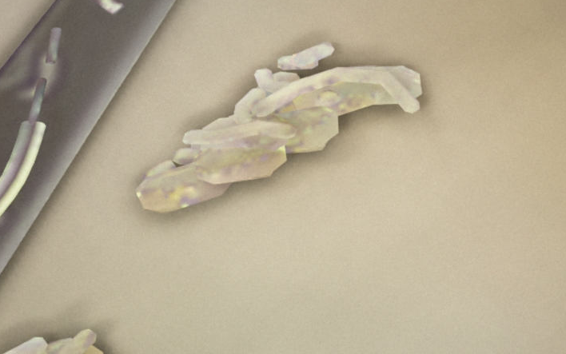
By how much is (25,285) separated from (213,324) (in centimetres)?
3.5

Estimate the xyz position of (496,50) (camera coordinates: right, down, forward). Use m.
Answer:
(0.041, -0.024, 0.438)

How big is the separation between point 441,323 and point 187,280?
0.152 feet

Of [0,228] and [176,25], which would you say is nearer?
[0,228]

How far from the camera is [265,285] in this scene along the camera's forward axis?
409mm

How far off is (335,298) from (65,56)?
72mm

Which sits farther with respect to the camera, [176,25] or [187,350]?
[176,25]

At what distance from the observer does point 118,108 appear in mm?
432

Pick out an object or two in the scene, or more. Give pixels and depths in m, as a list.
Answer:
- food scraps (292, 104): 0.426 m
- silver knife (113, 5): 0.439 m

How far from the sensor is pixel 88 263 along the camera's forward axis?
413mm

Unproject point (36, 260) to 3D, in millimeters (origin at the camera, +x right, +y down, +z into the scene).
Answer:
(-45, 15, 413)

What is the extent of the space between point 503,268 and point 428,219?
17 mm

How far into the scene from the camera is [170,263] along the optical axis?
412 mm

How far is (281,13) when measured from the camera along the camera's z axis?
17.48 inches

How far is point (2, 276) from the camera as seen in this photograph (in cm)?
41.2

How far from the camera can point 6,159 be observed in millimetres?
419

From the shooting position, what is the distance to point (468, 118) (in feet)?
1.41

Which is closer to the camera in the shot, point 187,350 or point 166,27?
point 187,350
